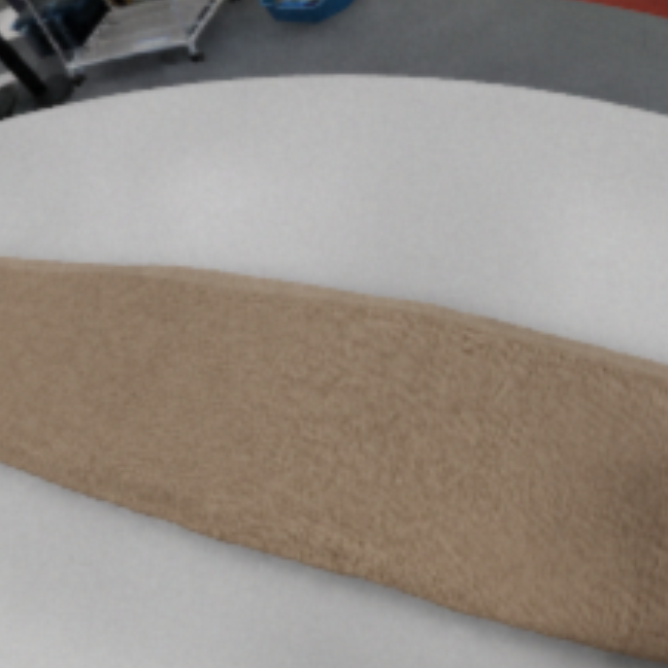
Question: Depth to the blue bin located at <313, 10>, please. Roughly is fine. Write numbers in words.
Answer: One hundred seventy-seven centimetres.

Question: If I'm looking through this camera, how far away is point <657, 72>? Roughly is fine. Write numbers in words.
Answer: One hundred forty-seven centimetres.

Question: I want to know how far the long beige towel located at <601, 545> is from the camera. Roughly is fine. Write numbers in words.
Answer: Twenty-seven centimetres.

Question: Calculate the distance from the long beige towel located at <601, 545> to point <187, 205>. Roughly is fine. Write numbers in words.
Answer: Thirty-seven centimetres.

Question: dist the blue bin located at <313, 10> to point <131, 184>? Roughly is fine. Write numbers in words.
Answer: One hundred sixty-one centimetres.

